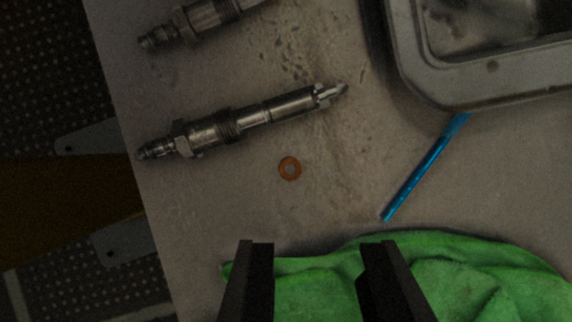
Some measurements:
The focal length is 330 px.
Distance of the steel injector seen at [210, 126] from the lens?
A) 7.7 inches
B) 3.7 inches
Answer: A
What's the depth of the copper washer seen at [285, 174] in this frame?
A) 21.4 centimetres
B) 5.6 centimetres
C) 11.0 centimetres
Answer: A
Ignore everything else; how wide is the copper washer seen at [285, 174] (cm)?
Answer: 1.5 centimetres
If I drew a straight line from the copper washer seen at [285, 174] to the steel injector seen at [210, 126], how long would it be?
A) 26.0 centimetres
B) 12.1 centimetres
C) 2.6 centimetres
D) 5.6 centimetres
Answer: D
